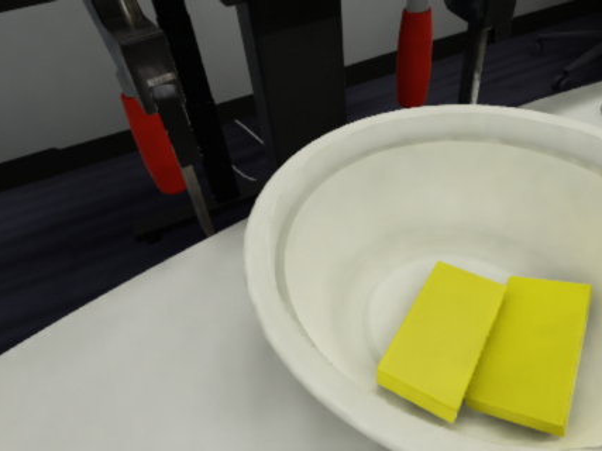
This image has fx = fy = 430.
the yellow block at x=457, y=340 depth estimate (cm)	15.7
the surface at x=371, y=258 → the yellow block at x=457, y=340 length (cm)	5.9
camera range to the surface at x=199, y=10 (cm)	156.4
closer: the surface at x=124, y=40 or the surface at x=299, y=358	surface at x=299, y=358
lens-to-surface at x=371, y=258 distance (cm)	20.4
the surface at x=199, y=82 distance to camera (cm)	110.6
camera-to-surface at x=23, y=272 distance (cm)	132.2
sensor-to-surface at x=9, y=212 distance (cm)	156.1
